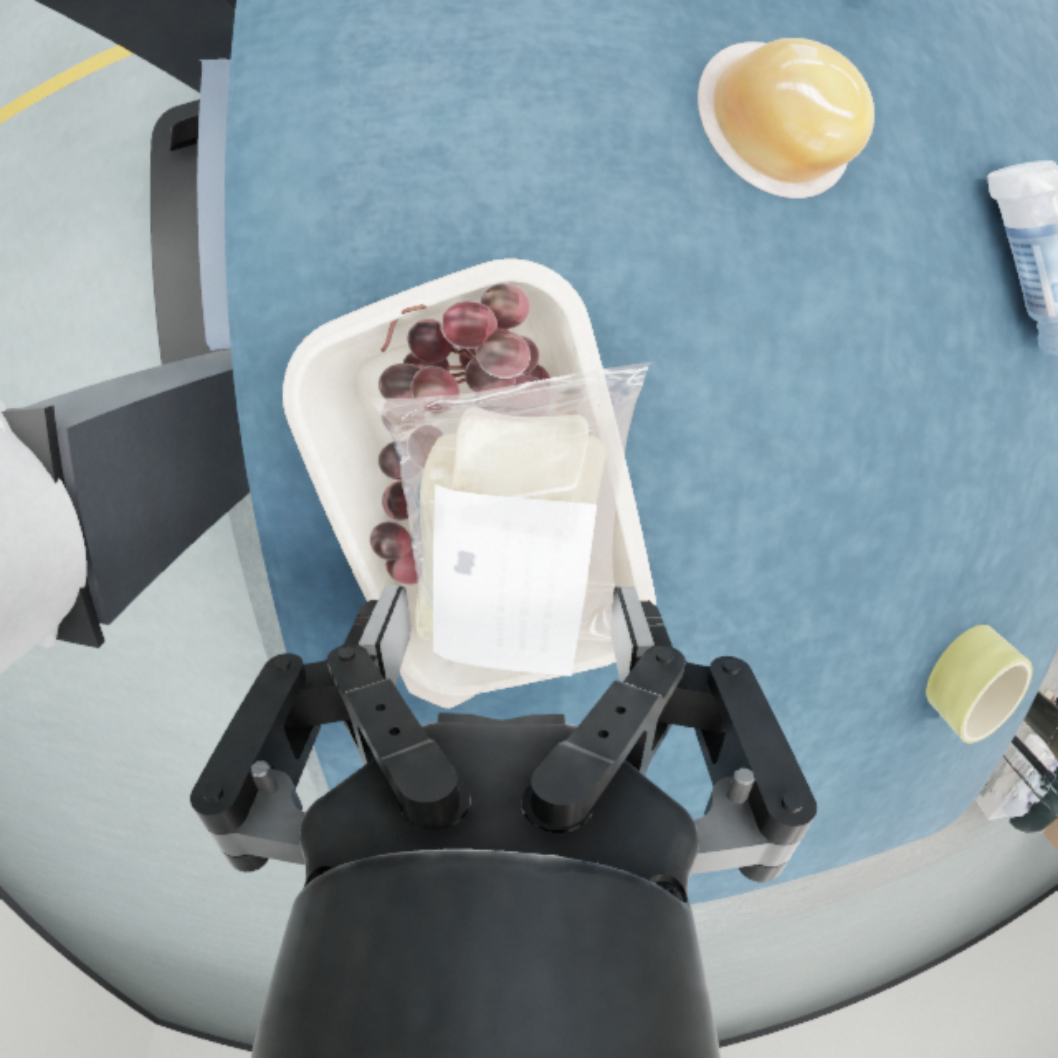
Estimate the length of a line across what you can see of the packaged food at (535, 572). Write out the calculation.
Real size ≈ 11.3 cm
Opposite edges: (511, 385), (549, 674)
Size in pixels = √((549 - 511)² + (674 - 385)²) = 291 px
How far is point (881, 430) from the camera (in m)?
0.276
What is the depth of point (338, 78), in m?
0.189
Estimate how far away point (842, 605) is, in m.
0.323
